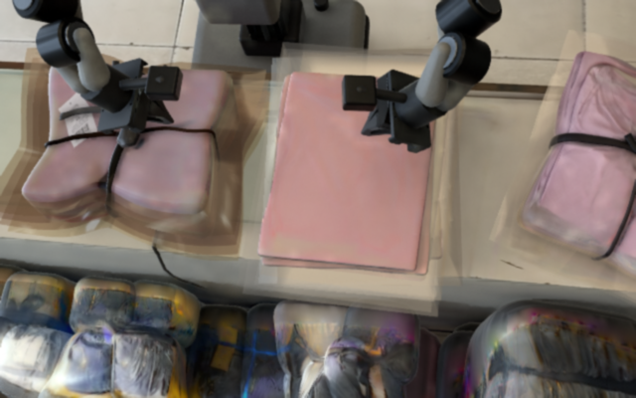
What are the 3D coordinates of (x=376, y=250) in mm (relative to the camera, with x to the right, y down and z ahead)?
(85, 75, 1017)

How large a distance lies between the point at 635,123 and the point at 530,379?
0.444 meters

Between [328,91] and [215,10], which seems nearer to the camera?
[328,91]

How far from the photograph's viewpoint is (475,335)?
1309 mm

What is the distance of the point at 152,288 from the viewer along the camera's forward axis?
1402 millimetres

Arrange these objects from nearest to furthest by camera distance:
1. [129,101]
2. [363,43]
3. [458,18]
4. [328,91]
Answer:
1. [458,18]
2. [129,101]
3. [328,91]
4. [363,43]

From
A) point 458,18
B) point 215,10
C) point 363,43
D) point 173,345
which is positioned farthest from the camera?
point 363,43

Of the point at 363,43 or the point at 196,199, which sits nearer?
the point at 196,199

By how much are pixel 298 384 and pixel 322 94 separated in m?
0.631

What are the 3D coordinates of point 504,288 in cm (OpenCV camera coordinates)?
(31.4, 15.0, 117.7)

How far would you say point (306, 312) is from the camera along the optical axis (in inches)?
55.45

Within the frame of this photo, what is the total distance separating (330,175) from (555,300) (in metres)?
0.489

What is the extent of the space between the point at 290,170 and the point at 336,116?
11.2 centimetres

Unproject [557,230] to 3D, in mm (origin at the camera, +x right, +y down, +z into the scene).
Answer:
(360, 47, 1045)

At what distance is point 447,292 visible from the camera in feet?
4.158

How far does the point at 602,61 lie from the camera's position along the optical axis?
1.088 metres

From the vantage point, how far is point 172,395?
4.395ft

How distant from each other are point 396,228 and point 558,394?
1.335 feet

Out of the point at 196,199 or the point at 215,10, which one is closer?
the point at 196,199

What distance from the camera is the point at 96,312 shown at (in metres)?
1.376

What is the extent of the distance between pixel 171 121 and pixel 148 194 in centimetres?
11.7

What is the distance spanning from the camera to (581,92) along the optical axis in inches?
42.71

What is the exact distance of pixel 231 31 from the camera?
6.305 feet
